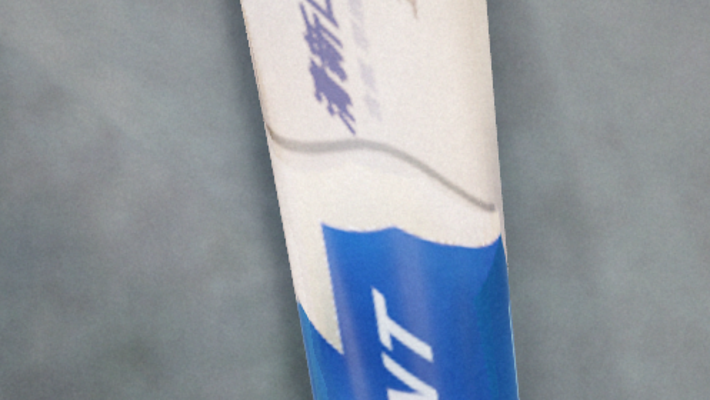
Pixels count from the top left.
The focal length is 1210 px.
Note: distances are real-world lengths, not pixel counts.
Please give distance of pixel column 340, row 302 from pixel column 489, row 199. around 3.2 centimetres
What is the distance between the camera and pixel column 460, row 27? around 21.5 centimetres
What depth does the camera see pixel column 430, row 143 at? around 21.1 centimetres
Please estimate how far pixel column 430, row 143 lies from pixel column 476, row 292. around 2.7 centimetres
